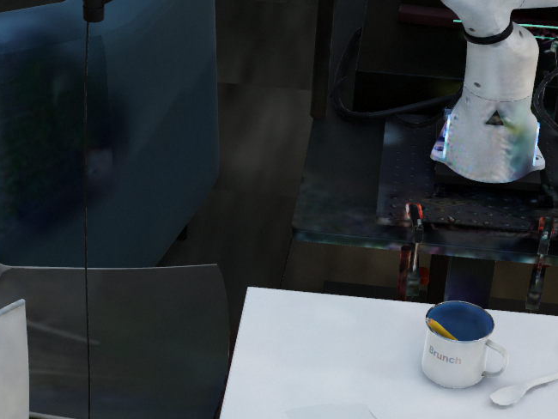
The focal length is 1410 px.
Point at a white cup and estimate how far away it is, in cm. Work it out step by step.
Position in the image: (465, 367)
Edges: (463, 387), (469, 303)
Apparent size = √((469 − 463)² + (387 − 303)²) = 84 px
Physical size ≈ 12.2 cm
Depth = focal length × physical size ÷ apparent size = 1410 × 12.2 ÷ 84 = 204.8 cm
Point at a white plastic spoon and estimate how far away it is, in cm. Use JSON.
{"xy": [512, 396], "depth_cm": 199.0}
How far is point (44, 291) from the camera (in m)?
2.61
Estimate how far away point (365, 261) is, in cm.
351.8
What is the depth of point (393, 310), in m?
2.15
